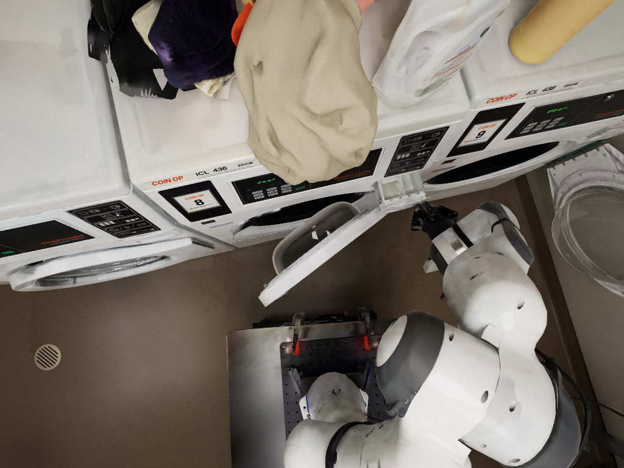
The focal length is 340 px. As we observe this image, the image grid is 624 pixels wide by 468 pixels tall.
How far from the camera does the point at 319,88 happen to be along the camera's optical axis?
18.97 inches

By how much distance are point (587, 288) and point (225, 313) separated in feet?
5.653

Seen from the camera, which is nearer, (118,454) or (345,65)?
(345,65)

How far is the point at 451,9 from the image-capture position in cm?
44.7

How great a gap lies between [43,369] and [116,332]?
1.261 ft

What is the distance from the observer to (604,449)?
167.4 cm

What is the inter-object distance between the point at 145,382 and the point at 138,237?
1145 mm

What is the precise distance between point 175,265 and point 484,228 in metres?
1.521

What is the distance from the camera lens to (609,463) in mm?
1660

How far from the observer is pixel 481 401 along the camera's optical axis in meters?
0.331

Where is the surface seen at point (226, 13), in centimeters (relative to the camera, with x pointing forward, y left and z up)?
(55.6, 14.1, 36.2)

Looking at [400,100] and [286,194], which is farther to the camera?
[286,194]

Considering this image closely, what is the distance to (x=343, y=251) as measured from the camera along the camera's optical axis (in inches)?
70.36

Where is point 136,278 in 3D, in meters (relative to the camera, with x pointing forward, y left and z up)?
(1.738, 0.901, -0.227)

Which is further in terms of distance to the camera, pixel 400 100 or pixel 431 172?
pixel 431 172

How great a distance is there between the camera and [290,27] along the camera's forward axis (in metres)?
0.499

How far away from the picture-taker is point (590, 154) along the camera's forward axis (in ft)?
3.909
